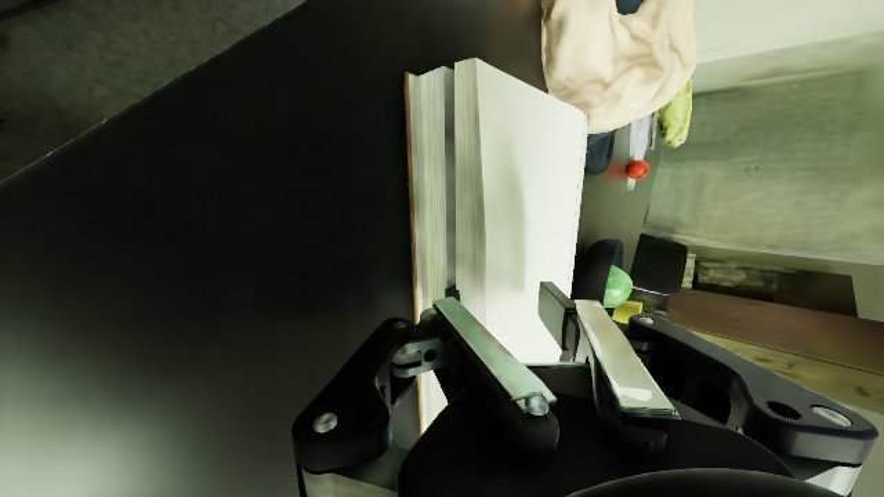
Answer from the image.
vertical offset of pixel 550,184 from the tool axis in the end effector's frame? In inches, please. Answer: The TCP, moving up or down in the gripper's frame to center on pixel 550,184, needs to go 2.4 in up.
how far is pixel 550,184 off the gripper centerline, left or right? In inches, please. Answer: My estimate is 1.7 in to the right.
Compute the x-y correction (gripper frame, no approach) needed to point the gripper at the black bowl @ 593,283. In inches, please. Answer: Move the gripper 7.8 in to the right and 3.8 in down.
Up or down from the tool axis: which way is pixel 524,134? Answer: To aim directly at pixel 524,134, the end effector must shift, in its own frame, up.
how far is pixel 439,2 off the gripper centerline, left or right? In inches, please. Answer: My estimate is 1.3 in to the left.
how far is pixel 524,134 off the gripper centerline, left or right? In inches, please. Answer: My estimate is 0.5 in to the right.
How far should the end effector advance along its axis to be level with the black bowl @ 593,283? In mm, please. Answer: 252 mm or so.
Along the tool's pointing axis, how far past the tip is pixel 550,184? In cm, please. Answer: 4.8 cm ahead.
